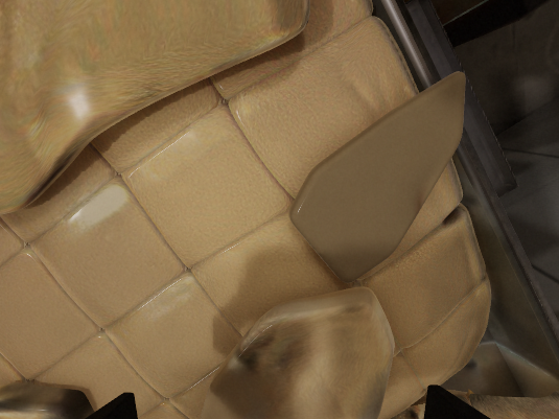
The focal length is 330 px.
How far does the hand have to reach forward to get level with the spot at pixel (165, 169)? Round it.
Around 3 cm.
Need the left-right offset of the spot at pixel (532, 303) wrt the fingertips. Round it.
10 cm to the right.
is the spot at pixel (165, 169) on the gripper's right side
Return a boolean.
False
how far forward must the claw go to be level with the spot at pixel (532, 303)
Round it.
Around 4 cm.
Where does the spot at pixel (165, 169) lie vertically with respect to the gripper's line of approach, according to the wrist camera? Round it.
7 cm up.
